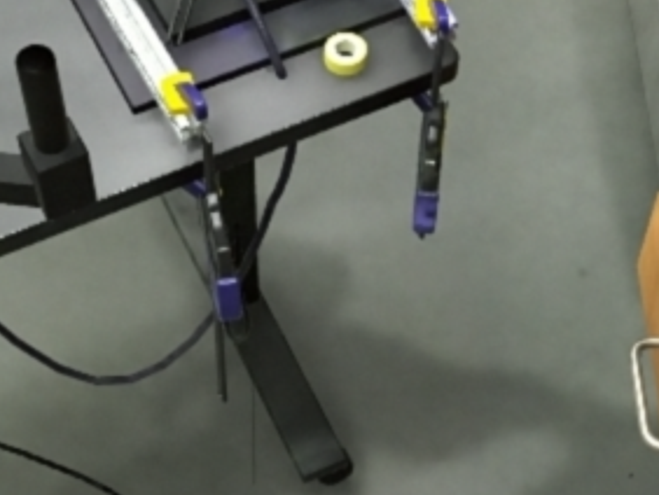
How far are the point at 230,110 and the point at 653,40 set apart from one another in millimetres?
1047

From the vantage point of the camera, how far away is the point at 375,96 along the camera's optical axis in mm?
1542

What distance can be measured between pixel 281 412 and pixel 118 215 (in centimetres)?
43.9

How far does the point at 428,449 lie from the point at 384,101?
794mm

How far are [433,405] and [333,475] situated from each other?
0.604 feet

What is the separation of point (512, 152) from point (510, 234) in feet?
0.473

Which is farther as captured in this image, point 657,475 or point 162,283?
point 162,283

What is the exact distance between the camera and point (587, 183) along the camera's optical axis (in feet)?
8.126

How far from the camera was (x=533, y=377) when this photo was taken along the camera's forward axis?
2.300m

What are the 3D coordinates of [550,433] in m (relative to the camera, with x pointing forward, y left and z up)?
(2.254, -0.290, -0.244)

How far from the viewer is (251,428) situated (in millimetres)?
2254

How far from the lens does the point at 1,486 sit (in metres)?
2.205

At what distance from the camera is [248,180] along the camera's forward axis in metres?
2.034

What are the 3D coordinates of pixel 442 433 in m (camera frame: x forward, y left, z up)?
(2.253, -0.148, -0.243)

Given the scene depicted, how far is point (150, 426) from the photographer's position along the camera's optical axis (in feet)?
7.397

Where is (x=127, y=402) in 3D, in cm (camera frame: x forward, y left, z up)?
(227.4, 26.7, -20.5)

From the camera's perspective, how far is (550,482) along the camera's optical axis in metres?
2.215

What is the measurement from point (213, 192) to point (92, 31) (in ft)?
0.635

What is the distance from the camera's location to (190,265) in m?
2.394
